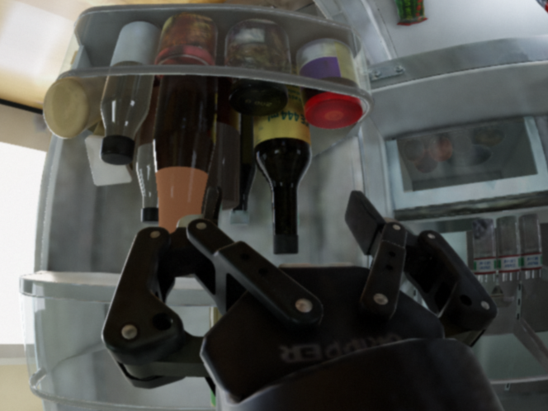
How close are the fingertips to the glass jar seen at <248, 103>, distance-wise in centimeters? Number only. 13.7
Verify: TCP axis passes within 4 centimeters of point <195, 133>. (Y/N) N
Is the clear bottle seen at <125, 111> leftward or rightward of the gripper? left
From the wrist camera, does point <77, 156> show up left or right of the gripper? left
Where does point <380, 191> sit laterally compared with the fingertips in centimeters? right by 25.4
